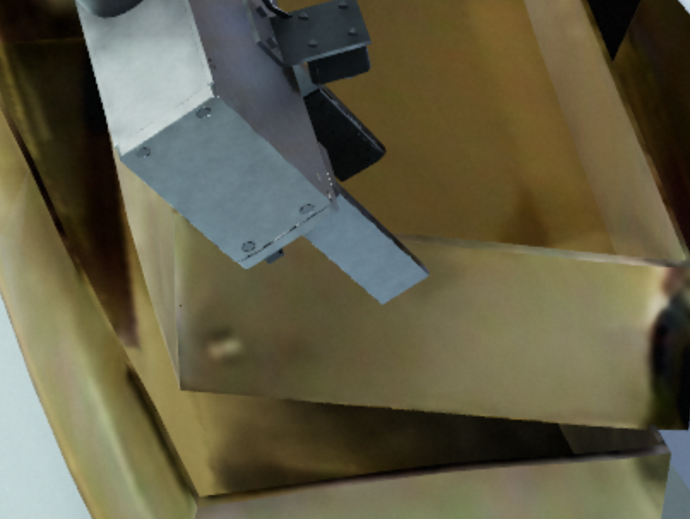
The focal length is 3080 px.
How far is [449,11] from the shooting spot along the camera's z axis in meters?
1.517

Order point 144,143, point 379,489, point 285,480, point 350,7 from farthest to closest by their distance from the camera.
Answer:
point 285,480
point 379,489
point 350,7
point 144,143

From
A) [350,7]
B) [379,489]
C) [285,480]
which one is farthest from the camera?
[285,480]

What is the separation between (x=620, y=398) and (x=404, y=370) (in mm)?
103

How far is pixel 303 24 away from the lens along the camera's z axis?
118.8 cm

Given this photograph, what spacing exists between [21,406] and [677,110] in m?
0.352

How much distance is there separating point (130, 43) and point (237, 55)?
0.040 metres

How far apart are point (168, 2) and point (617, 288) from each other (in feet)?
0.940

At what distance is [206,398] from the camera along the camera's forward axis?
140.7 cm

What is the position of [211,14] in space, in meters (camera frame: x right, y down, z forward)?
(-0.049, -0.090, 1.132)

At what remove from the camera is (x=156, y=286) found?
4.304 ft

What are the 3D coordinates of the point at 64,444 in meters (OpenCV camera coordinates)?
(-0.124, 0.082, 1.361)

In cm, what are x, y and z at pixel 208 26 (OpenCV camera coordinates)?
(-5.0, -8.4, 111.9)

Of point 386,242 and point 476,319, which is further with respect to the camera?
point 476,319

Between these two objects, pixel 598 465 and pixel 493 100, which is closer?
pixel 598 465

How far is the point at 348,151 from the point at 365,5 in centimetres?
21.7

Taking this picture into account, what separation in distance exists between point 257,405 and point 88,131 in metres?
0.181

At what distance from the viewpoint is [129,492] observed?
131.1 cm

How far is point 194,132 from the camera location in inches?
43.02

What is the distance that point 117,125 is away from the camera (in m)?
1.102

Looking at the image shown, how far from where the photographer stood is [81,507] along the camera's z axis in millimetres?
1370

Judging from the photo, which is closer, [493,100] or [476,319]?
[476,319]

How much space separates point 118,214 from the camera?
4.791ft
